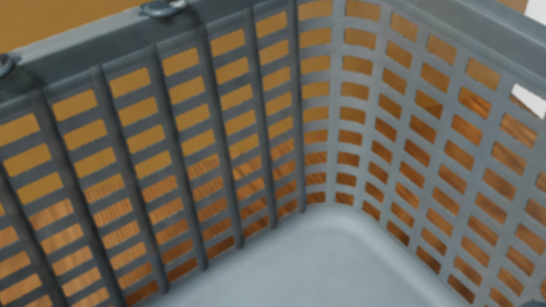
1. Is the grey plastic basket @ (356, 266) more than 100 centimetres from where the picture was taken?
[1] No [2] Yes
1
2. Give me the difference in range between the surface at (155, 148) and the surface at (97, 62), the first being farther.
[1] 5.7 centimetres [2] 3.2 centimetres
1
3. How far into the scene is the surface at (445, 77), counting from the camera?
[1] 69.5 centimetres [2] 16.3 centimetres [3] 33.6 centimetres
1
